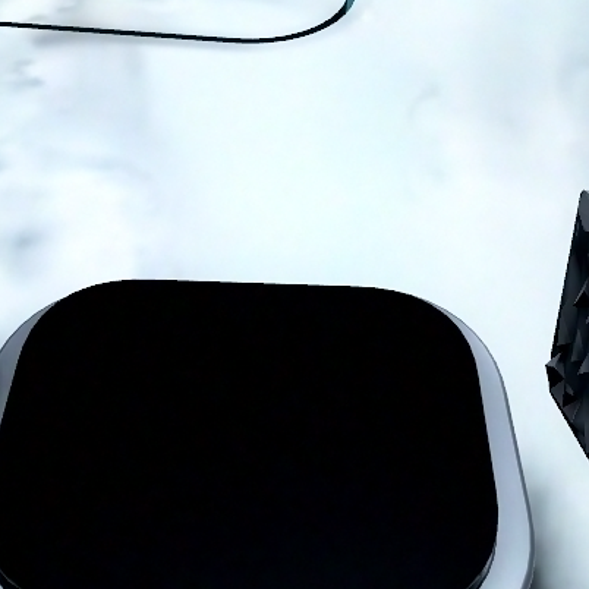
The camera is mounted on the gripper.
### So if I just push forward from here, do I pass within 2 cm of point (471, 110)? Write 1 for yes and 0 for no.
0

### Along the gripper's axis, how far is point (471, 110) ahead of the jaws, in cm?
9.4

